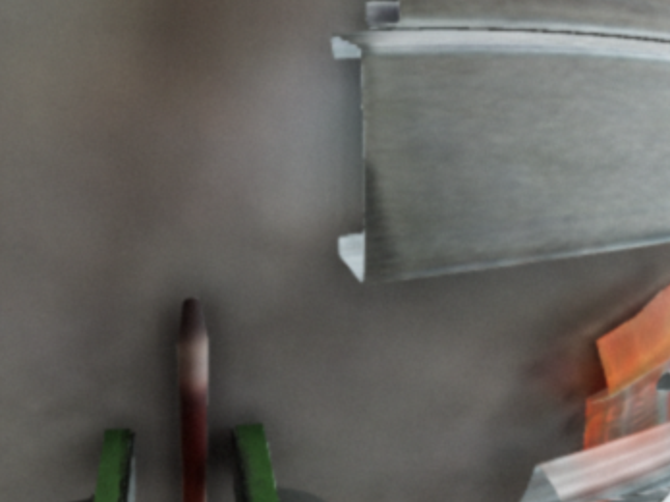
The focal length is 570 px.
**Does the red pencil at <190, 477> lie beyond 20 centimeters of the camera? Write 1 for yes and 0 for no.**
0

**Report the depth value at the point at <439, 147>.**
About 10.6 centimeters

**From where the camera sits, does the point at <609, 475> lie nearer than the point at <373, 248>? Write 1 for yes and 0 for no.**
0

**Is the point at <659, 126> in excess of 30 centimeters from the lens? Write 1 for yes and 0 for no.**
0

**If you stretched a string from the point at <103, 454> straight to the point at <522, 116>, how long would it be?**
About 12.3 centimeters

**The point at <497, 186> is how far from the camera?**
About 11.3 centimeters

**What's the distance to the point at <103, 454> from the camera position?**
About 12.7 centimeters

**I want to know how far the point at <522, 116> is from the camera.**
About 10.8 centimeters

